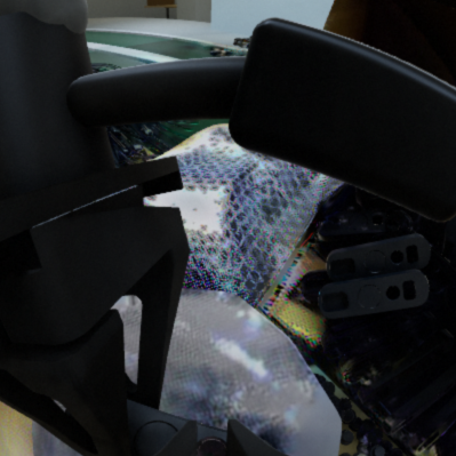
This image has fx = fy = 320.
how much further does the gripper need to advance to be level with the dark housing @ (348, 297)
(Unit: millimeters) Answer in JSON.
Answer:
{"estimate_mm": 135}
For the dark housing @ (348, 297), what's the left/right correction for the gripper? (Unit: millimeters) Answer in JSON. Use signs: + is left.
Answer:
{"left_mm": -111}
